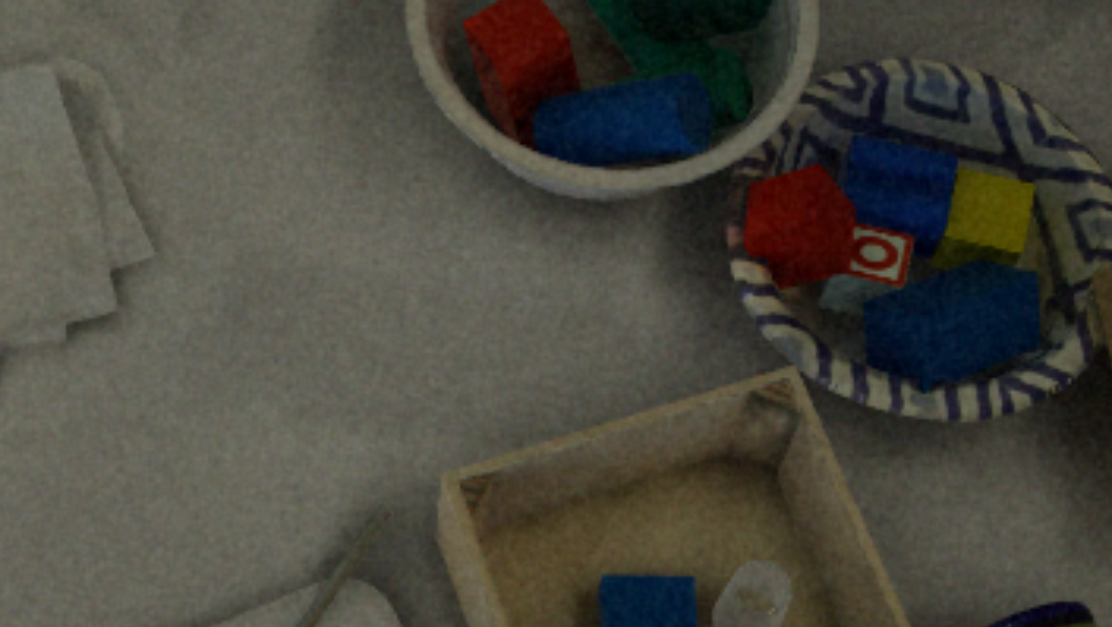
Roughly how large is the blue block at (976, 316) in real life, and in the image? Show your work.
Actual size ~ 6.7 cm
Opposite edges: (867, 357), (1039, 293)
Size in pixels = sqrt((1039 - 867)**2 + (357 - 293)**2) = 184 px
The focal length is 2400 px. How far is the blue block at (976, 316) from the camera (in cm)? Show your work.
Distance from the camera = focal length * actual size / size in pixels = 2400 * 6.7 / 184 = 87.4 cm
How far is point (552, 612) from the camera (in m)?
0.86
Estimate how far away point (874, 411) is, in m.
0.90
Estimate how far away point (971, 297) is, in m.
0.86
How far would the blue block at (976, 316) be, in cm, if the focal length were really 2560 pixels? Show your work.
Distance from the camera = focal length * actual size / size in pixels = 2560 * 6.7 / 184 = 93.2 cm
